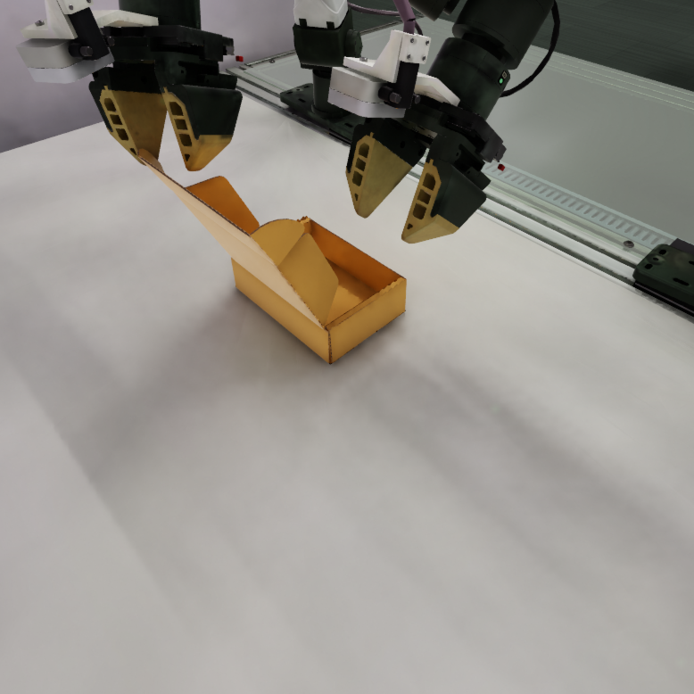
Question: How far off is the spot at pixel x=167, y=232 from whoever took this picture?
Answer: The camera is 63.0 cm from the spot at pixel x=167, y=232.

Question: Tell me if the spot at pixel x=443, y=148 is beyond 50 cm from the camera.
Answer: No.

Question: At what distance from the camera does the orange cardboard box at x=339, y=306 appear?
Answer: About 53.4 cm.

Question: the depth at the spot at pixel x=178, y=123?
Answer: Depth: 39.5 cm.

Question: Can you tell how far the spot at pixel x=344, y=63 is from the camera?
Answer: Around 34.6 cm.

